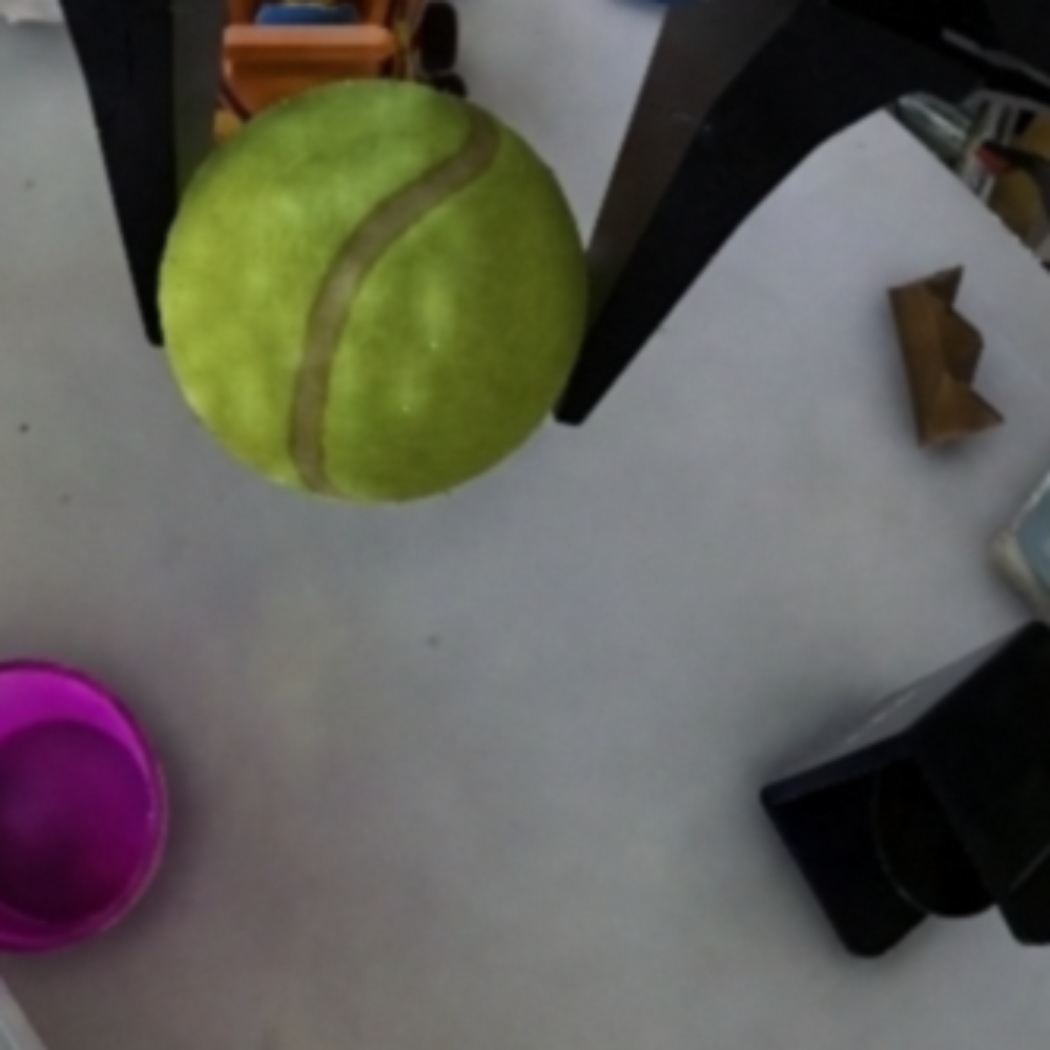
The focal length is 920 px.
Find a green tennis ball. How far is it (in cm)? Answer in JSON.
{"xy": [458, 297], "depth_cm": 10.5}
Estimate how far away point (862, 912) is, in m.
0.20
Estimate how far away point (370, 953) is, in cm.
19.1
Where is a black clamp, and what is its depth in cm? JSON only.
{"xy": [1016, 733], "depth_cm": 15.0}
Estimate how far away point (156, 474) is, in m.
0.23
